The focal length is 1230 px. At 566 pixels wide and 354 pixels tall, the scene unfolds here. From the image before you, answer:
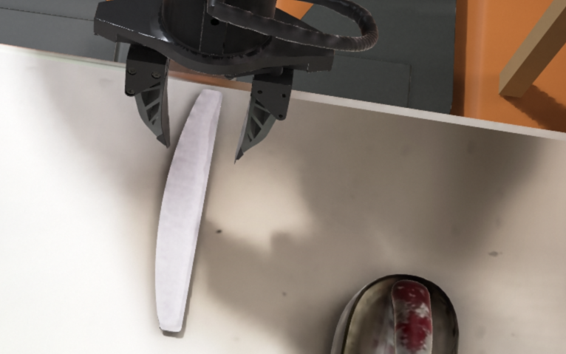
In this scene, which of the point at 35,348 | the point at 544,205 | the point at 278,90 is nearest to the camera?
the point at 278,90

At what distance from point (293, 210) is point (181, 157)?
9.1 centimetres

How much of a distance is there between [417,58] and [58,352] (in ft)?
3.68

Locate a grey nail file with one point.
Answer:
(174, 235)

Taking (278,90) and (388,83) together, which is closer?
(278,90)

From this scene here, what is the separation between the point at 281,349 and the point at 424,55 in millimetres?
1073

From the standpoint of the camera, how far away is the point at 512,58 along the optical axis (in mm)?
1879

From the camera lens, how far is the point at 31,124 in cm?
89.9

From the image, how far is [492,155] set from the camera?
0.93m

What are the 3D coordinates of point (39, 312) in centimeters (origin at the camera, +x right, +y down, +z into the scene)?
(-17.0, 9.5, 86.0)

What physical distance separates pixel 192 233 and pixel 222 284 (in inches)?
1.68

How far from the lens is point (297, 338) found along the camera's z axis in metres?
0.87

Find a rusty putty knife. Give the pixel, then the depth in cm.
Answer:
[417,335], 80.9 cm

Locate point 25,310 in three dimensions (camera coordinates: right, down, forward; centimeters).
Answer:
(-18.0, 9.3, 86.0)

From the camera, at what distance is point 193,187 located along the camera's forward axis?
0.89m

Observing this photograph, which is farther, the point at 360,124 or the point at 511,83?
the point at 511,83

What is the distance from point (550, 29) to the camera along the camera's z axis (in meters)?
1.70

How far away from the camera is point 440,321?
0.86 meters

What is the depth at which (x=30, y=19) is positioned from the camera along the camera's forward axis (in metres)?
1.82
